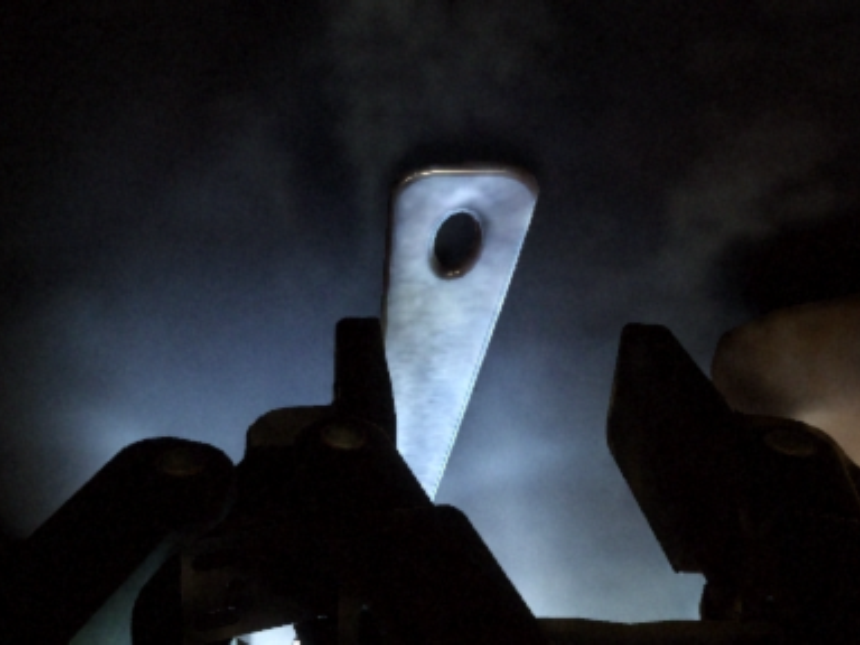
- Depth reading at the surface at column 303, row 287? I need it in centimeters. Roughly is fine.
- 17 centimeters.
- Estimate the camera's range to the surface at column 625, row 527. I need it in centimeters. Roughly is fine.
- 24 centimeters.
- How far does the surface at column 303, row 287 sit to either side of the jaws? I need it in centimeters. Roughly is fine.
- Left 3 centimeters.
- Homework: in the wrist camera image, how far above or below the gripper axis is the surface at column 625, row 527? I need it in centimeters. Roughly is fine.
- Down 6 centimeters.
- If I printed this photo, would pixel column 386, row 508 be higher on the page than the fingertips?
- No.
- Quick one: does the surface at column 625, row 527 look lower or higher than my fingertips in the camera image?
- Lower.
